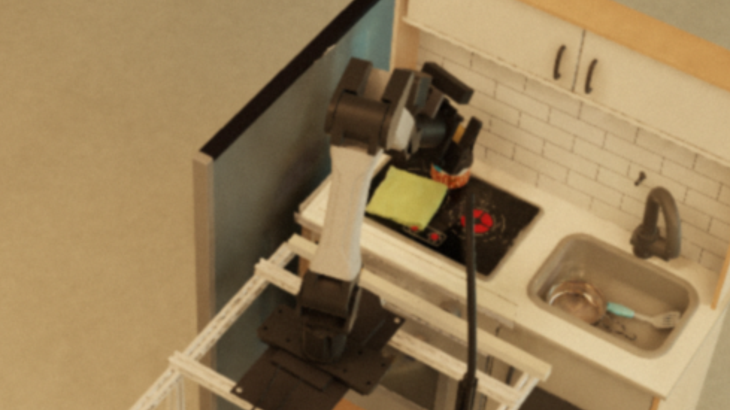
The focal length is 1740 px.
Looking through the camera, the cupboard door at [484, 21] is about 2.65 meters away.
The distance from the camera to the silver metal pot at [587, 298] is 2.83 meters.
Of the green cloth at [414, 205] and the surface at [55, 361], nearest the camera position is the green cloth at [414, 205].
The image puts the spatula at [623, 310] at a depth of 2.81 meters.
